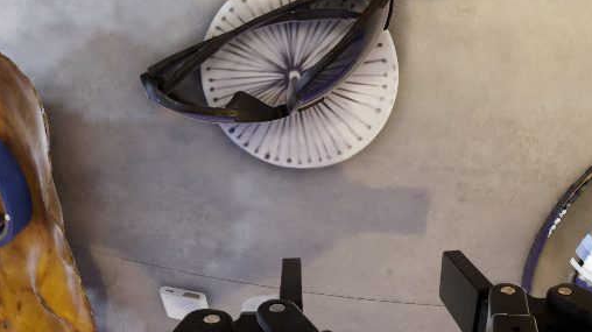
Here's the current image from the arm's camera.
Find which of the black sunglasses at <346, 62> and the wooden tray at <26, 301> is closer to the robot's fingertips.

The black sunglasses are closer.

Shift needed to aim at point <258, 39>, excluding any forward motion?

Roughly 1.9 inches to the left and 3.9 inches up.

How far left or right should I steer the arm to line up with point <310, 217>?

It comes to 0.8 inches to the left.

Along the approach direction, how far is point <310, 217> past the fingertips?

Around 3.5 inches forward.

What is the depth gap between the gripper fingertips and point <258, 39>, along the approach direction only?

Point <258, 39> is 2.3 inches ahead.

